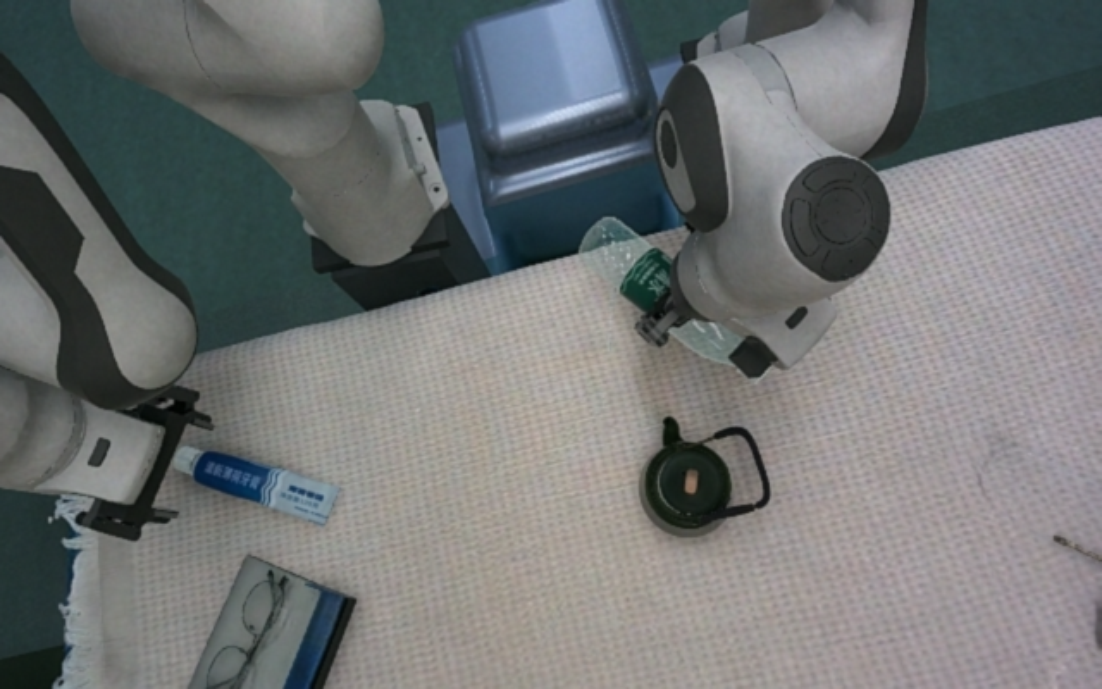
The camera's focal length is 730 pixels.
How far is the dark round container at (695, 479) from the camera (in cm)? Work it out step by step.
Actual size: about 12.7 cm
Edges: (640, 472), (769, 489)
Apparent size = sqrt((769 - 640)^2 + (489 - 472)^2) = 130 px
Distance = focal length * actual size / apparent size = 730 * 12.7 / 130 = 71.3 cm
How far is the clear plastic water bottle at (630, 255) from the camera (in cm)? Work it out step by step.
Actual size: about 5.6 cm
Edges: (609, 282), (644, 239)
Apparent size = sqrt((644 - 609)^2 + (282 - 239)^2) = 55 px
Distance = focal length * actual size / apparent size = 730 * 5.6 / 55 = 74.3 cm
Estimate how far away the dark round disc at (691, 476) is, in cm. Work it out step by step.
Actual size: about 6.1 cm
Edges: (691, 451), (691, 515)
Apparent size = 515 - 451 = 64 px
Distance = focal length * actual size / apparent size = 730 * 6.1 / 64 = 69.6 cm
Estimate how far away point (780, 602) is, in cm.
72.3
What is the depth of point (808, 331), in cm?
56.8
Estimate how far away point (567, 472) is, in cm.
79.2
